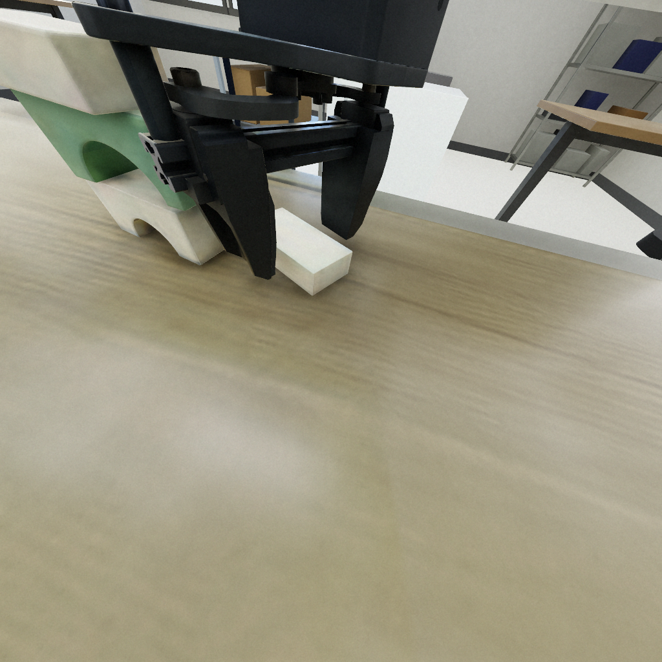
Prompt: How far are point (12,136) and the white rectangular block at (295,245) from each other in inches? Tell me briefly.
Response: The distance is about 11.8 inches.

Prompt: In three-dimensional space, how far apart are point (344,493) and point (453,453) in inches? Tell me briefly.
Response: I get 1.6 inches.

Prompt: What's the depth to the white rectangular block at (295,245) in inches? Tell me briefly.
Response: Roughly 4.2 inches from the viewpoint.

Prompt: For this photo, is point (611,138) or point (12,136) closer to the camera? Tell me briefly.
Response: Point (12,136).

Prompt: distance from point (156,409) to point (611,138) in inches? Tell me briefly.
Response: Approximately 80.3 inches.

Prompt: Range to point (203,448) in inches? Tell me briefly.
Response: It's 2.6 inches away.

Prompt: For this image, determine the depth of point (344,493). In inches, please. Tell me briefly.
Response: The camera is 2.5 inches from point (344,493).

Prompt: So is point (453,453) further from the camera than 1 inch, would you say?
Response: Yes

